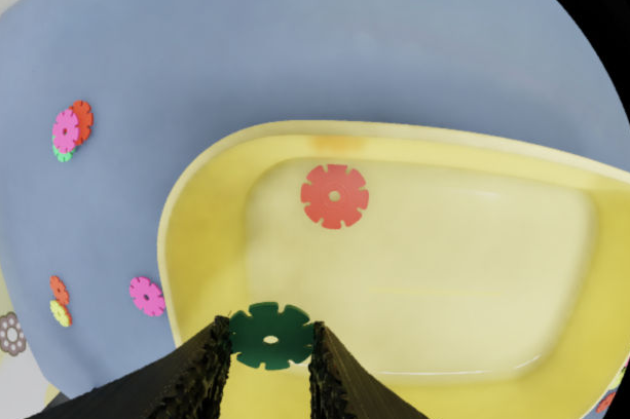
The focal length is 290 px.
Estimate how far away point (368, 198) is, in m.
0.13
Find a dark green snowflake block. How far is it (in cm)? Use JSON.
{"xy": [267, 312], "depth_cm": 9.0}
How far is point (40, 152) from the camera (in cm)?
18.5
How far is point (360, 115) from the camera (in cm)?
12.5
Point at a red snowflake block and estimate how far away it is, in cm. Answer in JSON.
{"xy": [85, 108], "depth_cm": 15.7}
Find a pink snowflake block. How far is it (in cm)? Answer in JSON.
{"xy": [67, 147], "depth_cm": 16.4}
